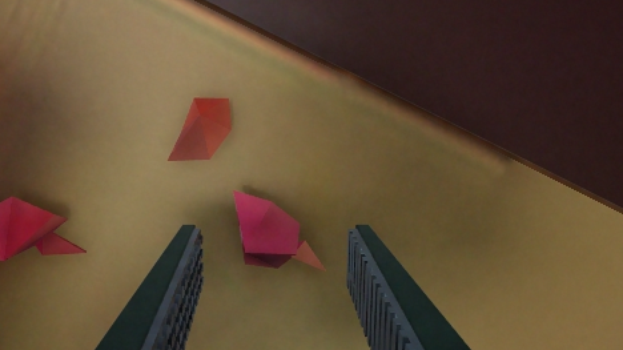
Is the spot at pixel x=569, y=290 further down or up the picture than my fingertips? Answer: In the picture, the spot at pixel x=569, y=290 appears further down.
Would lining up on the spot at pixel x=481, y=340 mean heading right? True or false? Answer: true
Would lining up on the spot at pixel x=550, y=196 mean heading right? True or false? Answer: true
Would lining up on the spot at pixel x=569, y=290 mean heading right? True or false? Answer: true
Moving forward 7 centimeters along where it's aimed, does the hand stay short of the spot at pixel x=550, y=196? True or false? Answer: false
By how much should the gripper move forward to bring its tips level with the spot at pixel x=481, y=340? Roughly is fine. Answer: It's 3 centimeters.
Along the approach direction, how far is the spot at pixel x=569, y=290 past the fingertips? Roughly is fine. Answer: Estimated 3 centimeters.
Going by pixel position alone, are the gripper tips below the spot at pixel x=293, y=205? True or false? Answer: True.
